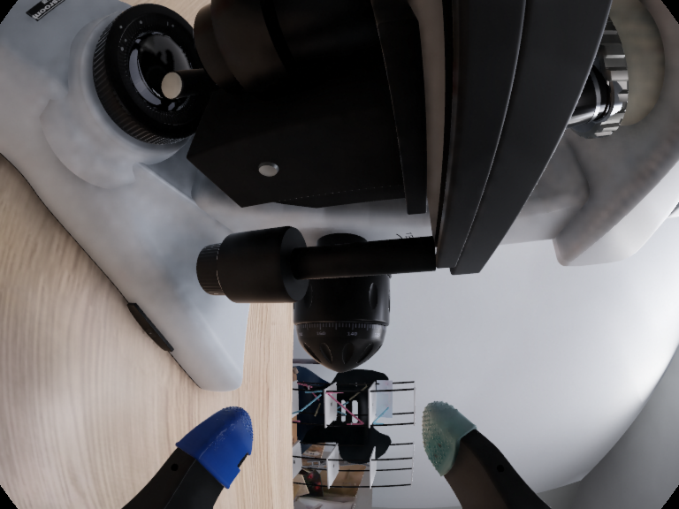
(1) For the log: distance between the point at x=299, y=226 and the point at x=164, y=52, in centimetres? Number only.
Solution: 10.6
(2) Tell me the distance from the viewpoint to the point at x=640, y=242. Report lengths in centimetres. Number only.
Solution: 10.3
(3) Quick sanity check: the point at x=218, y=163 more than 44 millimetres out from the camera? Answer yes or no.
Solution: yes
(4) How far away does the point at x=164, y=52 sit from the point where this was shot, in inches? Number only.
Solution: 3.0
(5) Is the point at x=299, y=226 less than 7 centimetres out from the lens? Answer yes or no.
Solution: no
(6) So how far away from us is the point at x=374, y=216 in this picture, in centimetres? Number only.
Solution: 13.9
